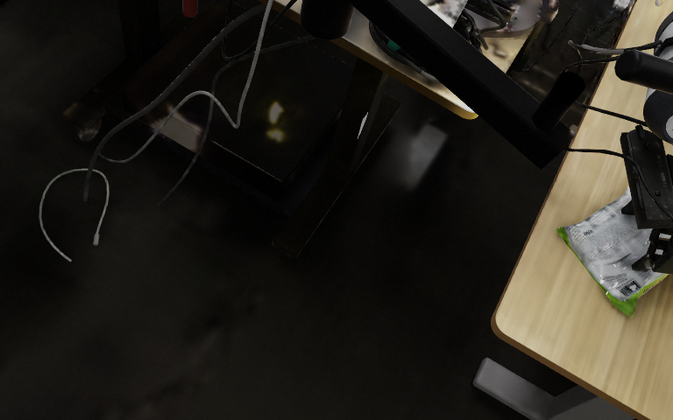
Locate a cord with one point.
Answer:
(261, 32)

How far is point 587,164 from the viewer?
0.997 m

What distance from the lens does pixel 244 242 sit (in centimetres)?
155.6

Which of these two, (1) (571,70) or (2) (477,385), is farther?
(1) (571,70)

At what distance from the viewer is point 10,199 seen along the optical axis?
150.7 centimetres

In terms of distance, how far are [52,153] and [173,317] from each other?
0.558 meters

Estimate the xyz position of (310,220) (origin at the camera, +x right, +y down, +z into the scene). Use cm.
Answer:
(-6.3, 2.7, 149.2)

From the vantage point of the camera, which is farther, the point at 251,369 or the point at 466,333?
the point at 466,333

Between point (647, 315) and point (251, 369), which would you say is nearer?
point (647, 315)

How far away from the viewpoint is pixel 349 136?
1.410 m

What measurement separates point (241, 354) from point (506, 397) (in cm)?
60.6

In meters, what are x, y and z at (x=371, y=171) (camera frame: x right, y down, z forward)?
(0.101, -0.110, 1.735)

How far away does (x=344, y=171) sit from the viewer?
4.980 feet

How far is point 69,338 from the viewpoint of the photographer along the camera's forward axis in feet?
4.481

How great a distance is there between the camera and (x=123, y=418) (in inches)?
51.28

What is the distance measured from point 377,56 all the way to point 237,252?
2.833 ft

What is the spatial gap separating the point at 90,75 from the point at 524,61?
1.288 metres

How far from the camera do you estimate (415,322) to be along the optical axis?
1.527 metres
